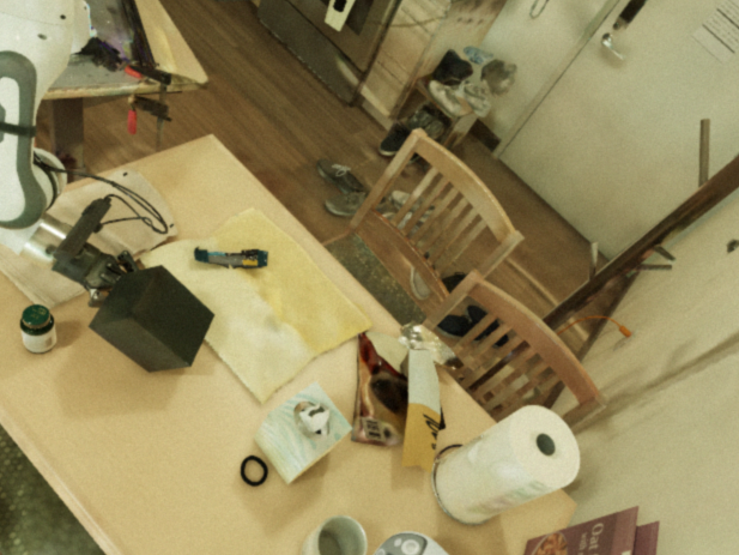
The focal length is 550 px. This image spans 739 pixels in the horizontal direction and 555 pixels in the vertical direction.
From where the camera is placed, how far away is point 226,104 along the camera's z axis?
106.29 inches

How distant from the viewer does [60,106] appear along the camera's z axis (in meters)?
1.475

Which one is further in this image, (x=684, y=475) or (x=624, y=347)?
(x=624, y=347)

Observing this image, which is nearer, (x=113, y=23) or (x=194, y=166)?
(x=194, y=166)

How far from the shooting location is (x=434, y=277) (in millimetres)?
1807

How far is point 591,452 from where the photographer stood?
1541 mm

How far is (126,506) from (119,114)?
1.961 metres

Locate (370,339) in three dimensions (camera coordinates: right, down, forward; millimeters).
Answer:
(3, 142, 1249)

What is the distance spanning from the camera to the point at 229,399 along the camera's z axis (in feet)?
3.561

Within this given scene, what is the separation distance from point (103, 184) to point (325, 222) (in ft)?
4.372

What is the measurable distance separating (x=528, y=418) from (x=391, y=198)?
1902mm

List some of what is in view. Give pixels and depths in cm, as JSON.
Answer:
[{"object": "black box", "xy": [144, 311], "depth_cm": 93.9}, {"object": "shoe rack", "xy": [441, 107], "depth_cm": 267.3}, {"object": "paper towel roll", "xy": [520, 457], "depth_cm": 92.1}, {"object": "chair", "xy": [364, 269], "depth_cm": 184.7}]

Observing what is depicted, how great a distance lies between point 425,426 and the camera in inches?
44.59

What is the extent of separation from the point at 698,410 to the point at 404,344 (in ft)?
2.264

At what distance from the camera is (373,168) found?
9.362 feet

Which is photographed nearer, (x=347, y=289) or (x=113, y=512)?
(x=113, y=512)

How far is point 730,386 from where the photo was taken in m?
1.202

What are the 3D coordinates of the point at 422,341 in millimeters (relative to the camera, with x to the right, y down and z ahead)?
(126, 152, 1301)
